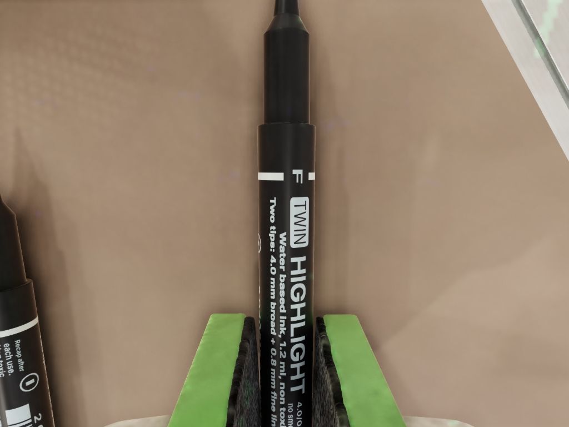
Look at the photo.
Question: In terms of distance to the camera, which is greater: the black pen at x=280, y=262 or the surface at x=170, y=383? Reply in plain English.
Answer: The surface at x=170, y=383 sits farther back.

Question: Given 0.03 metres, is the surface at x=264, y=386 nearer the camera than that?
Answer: No

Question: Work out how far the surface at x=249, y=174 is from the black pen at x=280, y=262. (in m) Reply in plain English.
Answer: ~0.026 metres

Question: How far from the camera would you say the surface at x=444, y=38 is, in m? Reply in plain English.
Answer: It's about 0.076 metres away.

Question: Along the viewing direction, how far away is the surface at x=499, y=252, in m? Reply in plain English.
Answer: It's roughly 0.082 metres from the lens.

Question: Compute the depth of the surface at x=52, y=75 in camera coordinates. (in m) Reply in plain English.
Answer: The depth is 0.076 metres.

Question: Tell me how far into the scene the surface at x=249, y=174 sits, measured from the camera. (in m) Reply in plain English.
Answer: The depth is 0.079 metres.

